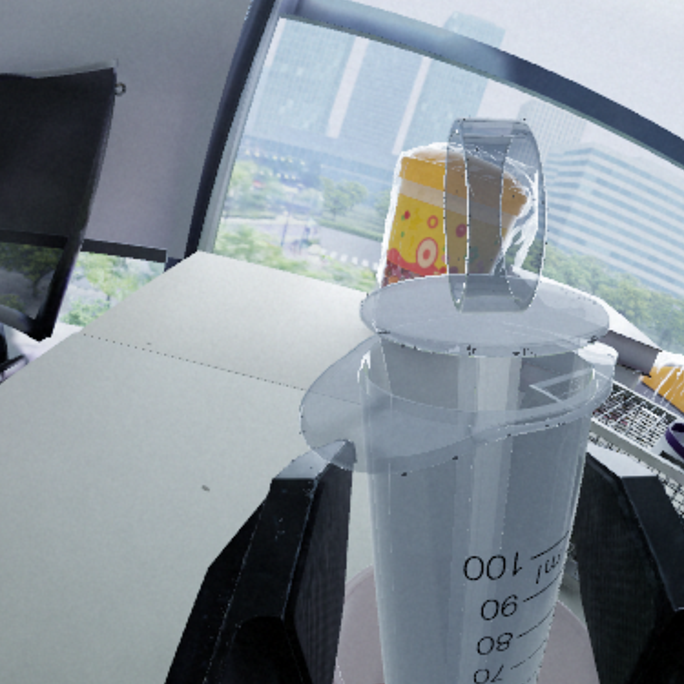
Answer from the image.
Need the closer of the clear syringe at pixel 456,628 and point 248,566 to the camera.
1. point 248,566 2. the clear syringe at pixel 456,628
1
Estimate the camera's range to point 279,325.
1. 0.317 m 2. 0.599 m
2
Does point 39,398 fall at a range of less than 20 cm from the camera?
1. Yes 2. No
2
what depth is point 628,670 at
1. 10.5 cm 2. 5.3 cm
2
